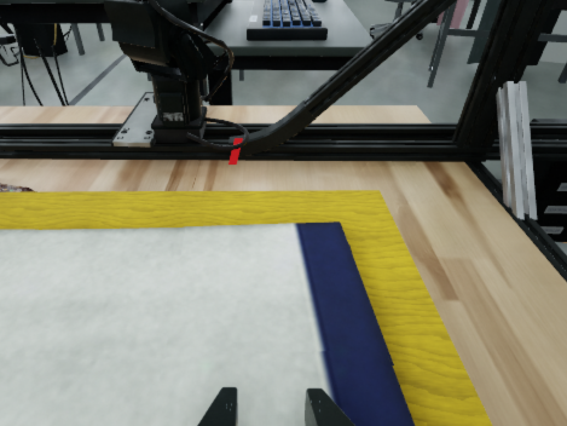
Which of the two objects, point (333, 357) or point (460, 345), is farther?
point (460, 345)

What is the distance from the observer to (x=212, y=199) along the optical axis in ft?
0.716

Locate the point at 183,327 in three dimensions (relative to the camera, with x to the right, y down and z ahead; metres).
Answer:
(-0.038, 0.043, 0.136)

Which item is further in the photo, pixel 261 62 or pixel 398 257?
pixel 261 62

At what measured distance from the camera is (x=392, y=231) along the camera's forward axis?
0.663 feet

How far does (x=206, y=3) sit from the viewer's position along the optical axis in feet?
2.715

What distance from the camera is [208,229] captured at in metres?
0.183

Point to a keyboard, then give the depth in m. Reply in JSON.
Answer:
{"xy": [296, 16], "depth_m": 0.747}

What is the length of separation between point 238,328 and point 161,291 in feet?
0.124

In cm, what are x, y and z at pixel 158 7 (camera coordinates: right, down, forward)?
(-11.9, -19.5, 33.9)

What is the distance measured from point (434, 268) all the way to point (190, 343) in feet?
0.852

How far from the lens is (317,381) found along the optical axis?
124 millimetres

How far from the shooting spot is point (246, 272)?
161 mm

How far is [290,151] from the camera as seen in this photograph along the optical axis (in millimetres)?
464

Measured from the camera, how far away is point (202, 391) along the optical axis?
118mm

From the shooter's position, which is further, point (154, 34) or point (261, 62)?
point (261, 62)

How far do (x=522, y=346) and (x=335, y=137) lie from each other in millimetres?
322

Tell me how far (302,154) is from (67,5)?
1.844ft
